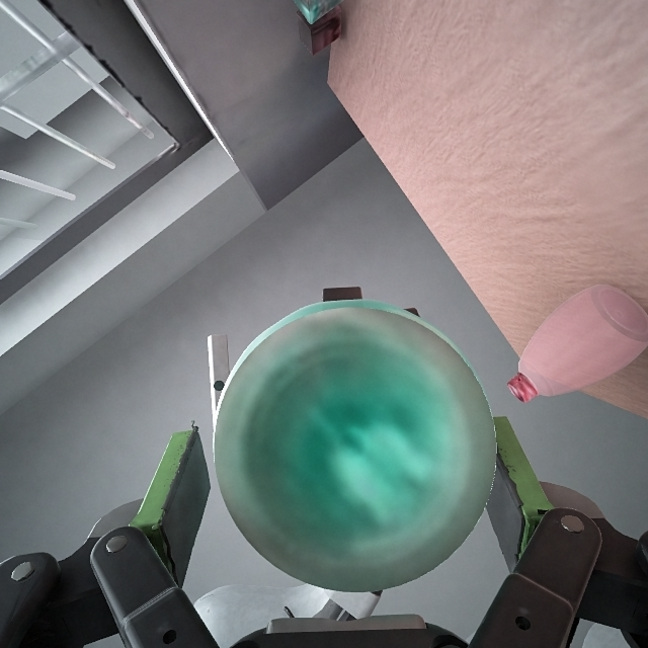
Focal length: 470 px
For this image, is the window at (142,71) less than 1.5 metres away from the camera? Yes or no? Yes
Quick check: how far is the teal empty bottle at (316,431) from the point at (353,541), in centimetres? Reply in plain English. The estimated distance from the point at (353,541) to the teal empty bottle at (316,431) is 3 centimetres.
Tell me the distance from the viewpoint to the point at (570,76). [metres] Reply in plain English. The point at (570,76) sits 0.34 metres from the camera.
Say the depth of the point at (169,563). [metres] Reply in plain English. From where the picture was taken, the point at (169,563) is about 0.12 metres away.
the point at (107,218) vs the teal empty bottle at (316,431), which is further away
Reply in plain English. Between the point at (107,218) and the teal empty bottle at (316,431), the more distant from the lens is the point at (107,218).
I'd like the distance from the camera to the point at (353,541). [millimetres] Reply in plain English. Seen from the camera, the point at (353,541) lies at a depth of 120 millimetres.
